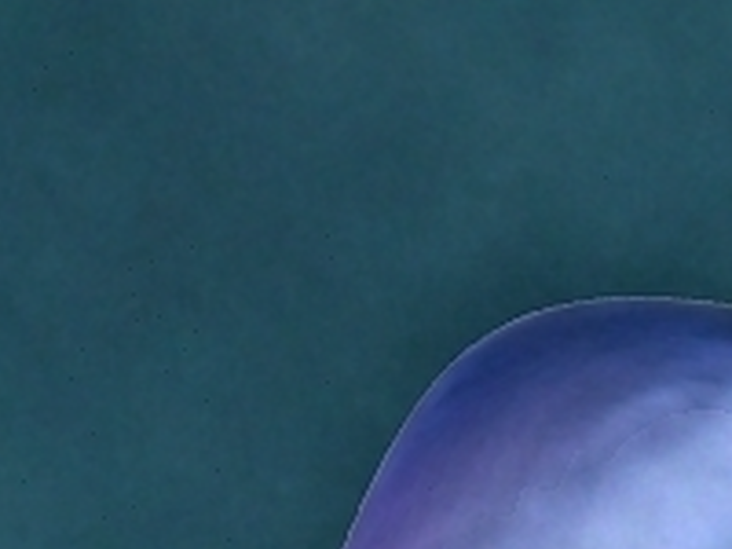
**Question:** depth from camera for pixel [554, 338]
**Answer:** 16.7 centimetres.

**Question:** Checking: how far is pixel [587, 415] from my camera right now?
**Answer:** 15.8 centimetres.

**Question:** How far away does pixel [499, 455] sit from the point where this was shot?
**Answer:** 15.8 centimetres.

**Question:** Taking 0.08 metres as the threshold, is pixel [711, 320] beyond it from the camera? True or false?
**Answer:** True.

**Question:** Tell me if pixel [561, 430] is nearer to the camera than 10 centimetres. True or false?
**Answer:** False.

